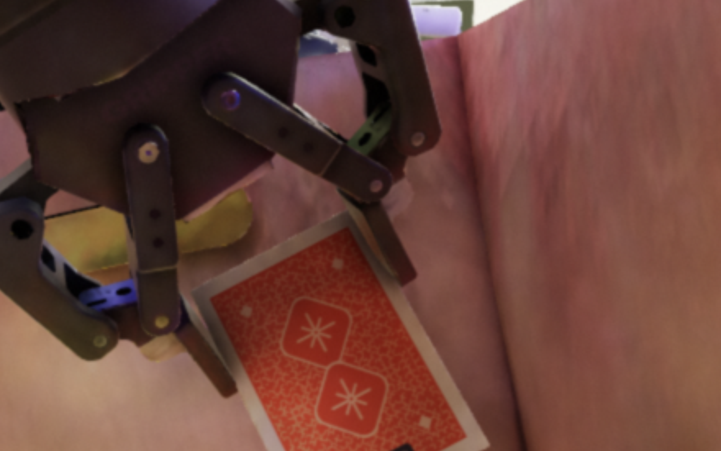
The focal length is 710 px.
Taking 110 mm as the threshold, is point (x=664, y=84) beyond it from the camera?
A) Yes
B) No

A

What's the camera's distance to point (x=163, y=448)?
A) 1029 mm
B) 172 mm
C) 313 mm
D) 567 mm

C

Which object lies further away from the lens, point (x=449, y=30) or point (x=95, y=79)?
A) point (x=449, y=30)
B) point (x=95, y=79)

A

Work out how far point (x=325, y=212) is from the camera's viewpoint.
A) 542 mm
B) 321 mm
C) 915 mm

B

